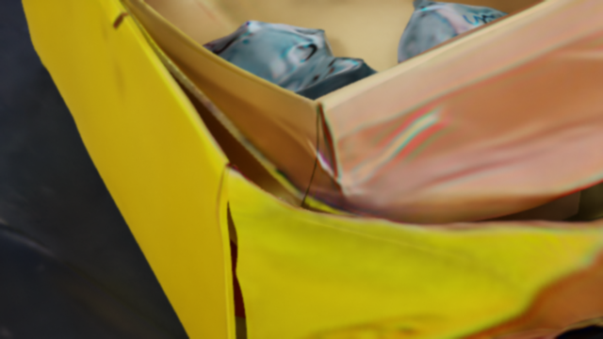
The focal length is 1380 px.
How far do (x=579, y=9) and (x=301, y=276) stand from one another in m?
0.13

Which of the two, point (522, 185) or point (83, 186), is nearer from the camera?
point (522, 185)

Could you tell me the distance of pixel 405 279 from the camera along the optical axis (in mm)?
503

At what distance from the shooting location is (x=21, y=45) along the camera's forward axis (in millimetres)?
735

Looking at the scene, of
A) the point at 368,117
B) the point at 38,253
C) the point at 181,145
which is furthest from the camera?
the point at 38,253

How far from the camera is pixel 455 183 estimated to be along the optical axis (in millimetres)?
481

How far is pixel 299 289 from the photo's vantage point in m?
0.48

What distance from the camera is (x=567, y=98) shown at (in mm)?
490

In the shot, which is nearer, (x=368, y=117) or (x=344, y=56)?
(x=368, y=117)

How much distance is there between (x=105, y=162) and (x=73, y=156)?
66 mm

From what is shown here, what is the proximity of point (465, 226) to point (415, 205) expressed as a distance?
0.061 feet

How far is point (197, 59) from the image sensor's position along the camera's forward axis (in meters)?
0.48

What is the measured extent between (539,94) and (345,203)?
0.08m

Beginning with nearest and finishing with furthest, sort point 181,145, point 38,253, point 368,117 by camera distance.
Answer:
1. point 368,117
2. point 181,145
3. point 38,253

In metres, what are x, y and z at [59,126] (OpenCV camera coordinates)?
(-0.118, -0.021, 0.677)

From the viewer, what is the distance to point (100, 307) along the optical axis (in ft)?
1.89

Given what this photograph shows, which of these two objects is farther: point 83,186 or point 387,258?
point 83,186

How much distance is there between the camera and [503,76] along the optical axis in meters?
0.47

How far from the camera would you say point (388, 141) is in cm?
46.0

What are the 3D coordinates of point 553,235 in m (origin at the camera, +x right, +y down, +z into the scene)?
(0.093, 0.024, 0.508)

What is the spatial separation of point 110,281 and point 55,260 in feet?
0.10

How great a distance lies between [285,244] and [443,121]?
6.8cm

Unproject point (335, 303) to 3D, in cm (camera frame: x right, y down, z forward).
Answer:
(1.2, 4.8, 49.5)
